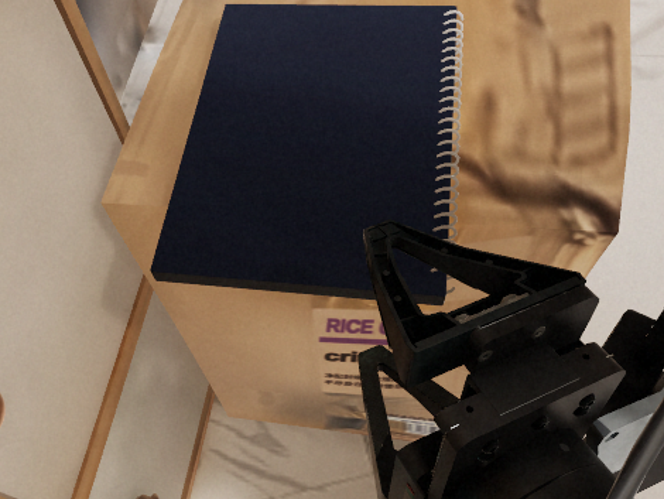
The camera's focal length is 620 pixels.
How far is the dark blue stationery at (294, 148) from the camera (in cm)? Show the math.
True size ≈ 15.7 cm
Edge pixels: (185, 145), (457, 154)
Apparent size = √((457 - 185)² + (154 - 145)²) = 272 px
Distance = focal length × true size / apparent size = 620 × 15.7 / 272 = 35.8 cm
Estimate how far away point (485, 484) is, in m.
0.21
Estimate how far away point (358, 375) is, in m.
0.56
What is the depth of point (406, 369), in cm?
20.0
